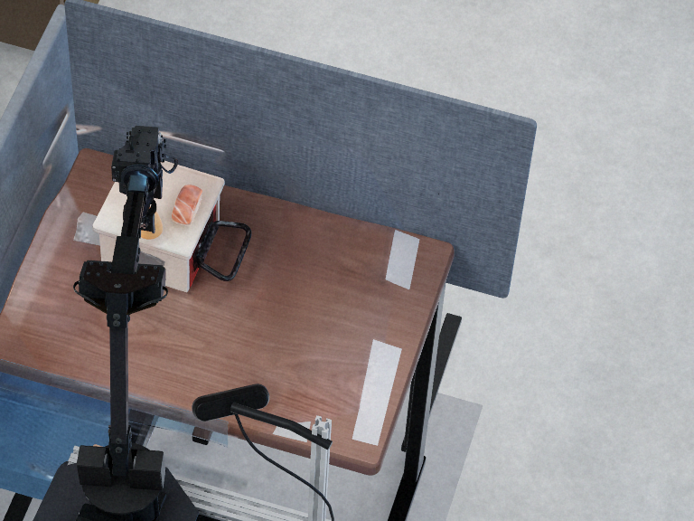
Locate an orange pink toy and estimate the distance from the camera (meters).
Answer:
(187, 196), 3.272 meters

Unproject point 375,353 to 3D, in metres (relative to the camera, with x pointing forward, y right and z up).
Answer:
(3.288, 0.040, -0.129)

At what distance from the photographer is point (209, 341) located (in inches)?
129.52

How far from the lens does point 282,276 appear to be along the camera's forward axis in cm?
335.6

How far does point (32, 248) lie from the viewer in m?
3.37

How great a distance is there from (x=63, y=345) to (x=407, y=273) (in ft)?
1.63

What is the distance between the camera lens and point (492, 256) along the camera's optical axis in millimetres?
3405

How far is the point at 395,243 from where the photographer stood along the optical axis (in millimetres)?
3395

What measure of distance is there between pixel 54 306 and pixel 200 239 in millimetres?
225

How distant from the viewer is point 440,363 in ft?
13.20

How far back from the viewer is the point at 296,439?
3.21 meters

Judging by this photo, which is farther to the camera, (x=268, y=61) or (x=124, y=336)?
(x=268, y=61)

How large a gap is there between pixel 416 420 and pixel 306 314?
0.47 meters

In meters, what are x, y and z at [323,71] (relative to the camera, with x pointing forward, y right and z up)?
(3.182, -0.032, 0.255)

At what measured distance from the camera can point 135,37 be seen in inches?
127.85

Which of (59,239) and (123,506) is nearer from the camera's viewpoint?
(123,506)

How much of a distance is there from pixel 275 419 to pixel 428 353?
2.643ft

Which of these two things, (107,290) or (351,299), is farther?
(351,299)
